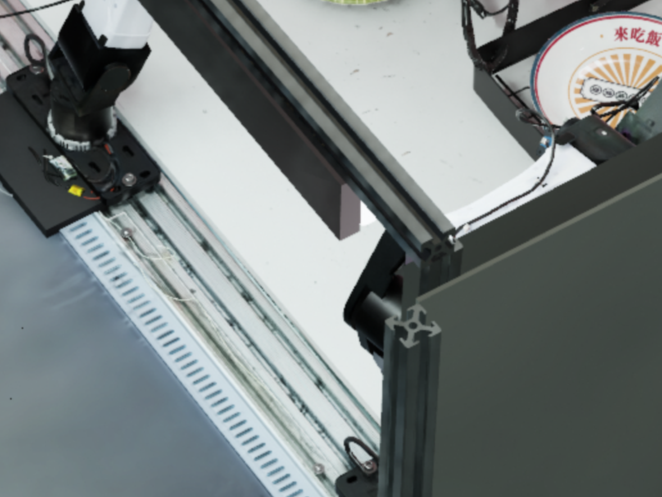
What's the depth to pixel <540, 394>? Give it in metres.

Along the camera's viewing axis, pixel <540, 394> is 3.20 meters out.

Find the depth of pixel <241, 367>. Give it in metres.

Pixel <241, 367> has a depth from the camera of 4.14 meters.

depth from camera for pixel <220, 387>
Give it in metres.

The picture puts pixel <220, 387> at a depth of 4.12 meters.

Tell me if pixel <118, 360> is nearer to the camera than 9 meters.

Yes.

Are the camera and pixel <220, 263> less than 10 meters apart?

Yes.

